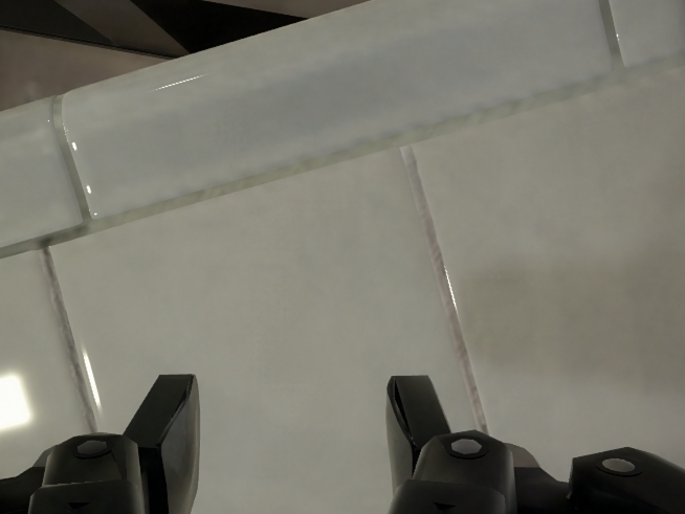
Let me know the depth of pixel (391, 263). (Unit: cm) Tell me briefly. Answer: The estimated depth of pixel (391, 263) from the camera is 26.9 centimeters.
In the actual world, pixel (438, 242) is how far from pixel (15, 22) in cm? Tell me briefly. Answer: Taking depth into account, pixel (438, 242) and pixel (15, 22) are 101.2 centimeters apart.
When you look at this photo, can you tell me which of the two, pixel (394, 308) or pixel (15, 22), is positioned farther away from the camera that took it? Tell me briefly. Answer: Of the two, pixel (394, 308) and pixel (15, 22), the farther is pixel (15, 22).
